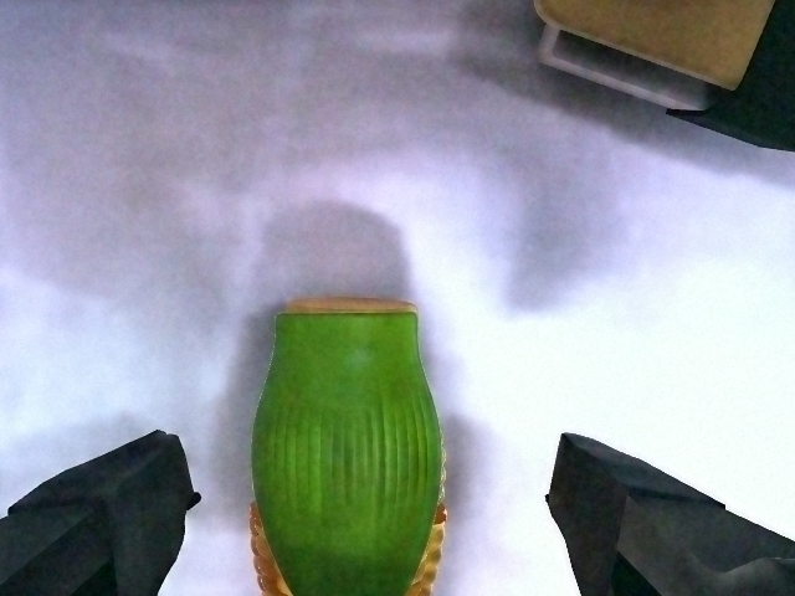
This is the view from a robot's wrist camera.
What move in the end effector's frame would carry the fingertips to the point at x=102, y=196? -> left by 2.2 in / up by 1.7 in / forward by 1.4 in
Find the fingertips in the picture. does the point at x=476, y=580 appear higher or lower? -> lower
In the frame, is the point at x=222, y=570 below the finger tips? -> yes
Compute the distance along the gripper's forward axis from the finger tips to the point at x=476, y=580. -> 1.4 in
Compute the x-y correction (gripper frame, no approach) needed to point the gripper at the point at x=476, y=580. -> right by 0.9 in / down by 1.8 in
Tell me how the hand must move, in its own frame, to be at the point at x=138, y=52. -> left by 1.9 in / up by 2.9 in / forward by 1.5 in
